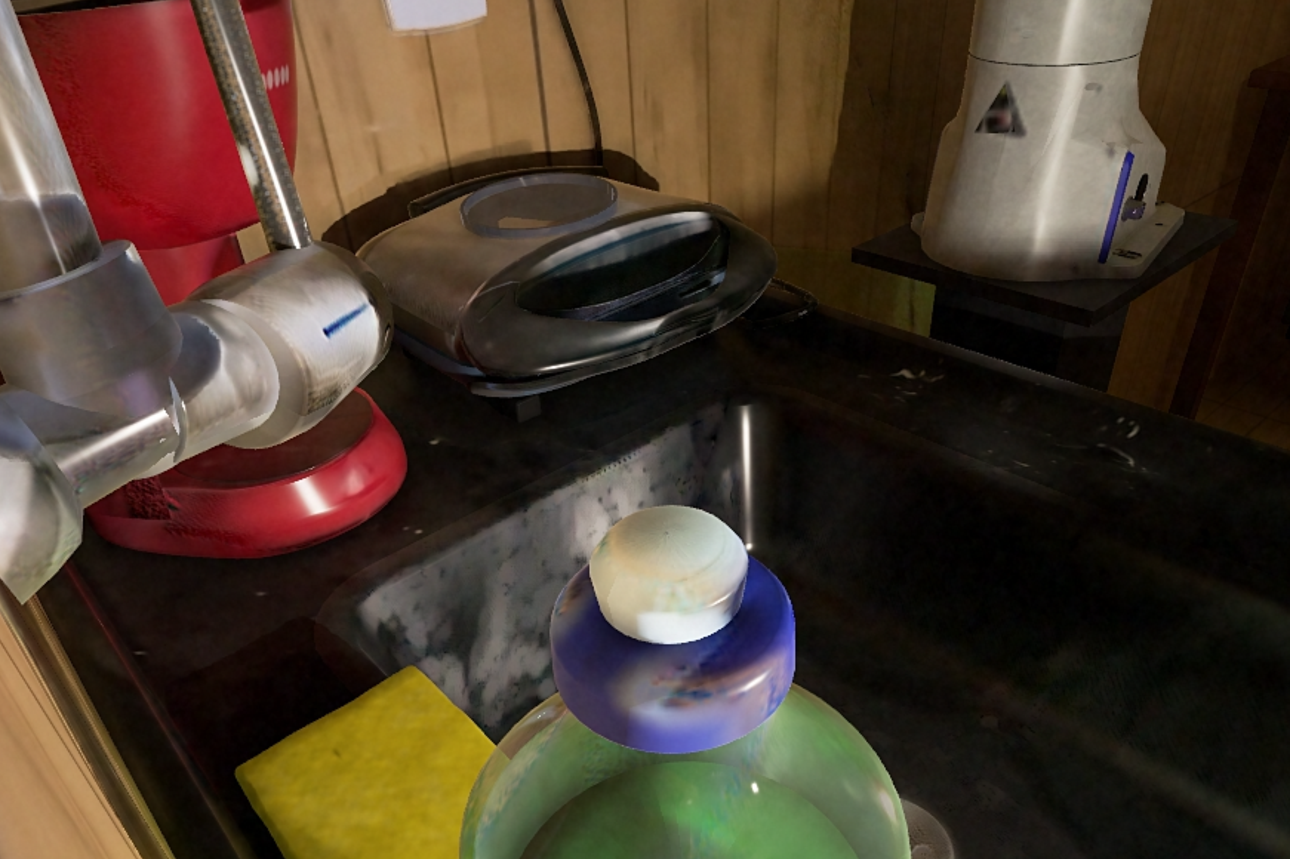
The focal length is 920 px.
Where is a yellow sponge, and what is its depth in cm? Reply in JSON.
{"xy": [354, 852], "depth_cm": 30.1}
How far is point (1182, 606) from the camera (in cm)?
42.4
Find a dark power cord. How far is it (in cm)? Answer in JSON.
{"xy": [596, 129], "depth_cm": 75.6}
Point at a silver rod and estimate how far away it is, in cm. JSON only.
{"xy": [273, 205], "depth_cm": 16.4}
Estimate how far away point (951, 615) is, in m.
0.511
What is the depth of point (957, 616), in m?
0.508
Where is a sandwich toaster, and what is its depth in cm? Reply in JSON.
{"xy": [456, 308], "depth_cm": 51.6}
